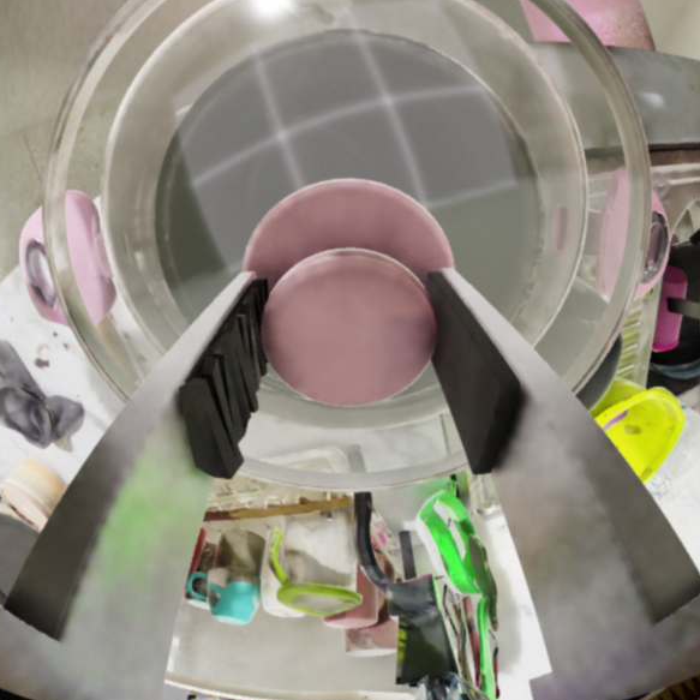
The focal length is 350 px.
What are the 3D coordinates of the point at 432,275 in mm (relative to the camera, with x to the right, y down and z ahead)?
(20, -18, 79)

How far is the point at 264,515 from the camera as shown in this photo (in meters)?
0.312

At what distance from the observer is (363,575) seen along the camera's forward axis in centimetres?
32.1

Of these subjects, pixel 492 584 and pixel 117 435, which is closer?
pixel 117 435

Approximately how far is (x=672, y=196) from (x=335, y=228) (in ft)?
1.379

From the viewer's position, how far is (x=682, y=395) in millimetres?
404

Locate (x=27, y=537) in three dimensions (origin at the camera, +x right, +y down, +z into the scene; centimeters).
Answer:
(-17.6, 10.3, 10.9)

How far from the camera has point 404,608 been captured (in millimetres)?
236

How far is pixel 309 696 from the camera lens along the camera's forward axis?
0.184 meters

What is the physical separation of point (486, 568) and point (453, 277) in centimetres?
34.6

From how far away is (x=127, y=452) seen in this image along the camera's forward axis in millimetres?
31

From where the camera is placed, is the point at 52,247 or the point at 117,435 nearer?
the point at 117,435

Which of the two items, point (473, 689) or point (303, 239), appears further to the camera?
point (473, 689)

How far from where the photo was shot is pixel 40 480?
1.249 ft

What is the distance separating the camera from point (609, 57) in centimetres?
6.3

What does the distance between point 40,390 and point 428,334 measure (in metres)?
0.502

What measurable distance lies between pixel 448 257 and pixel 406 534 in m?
0.488
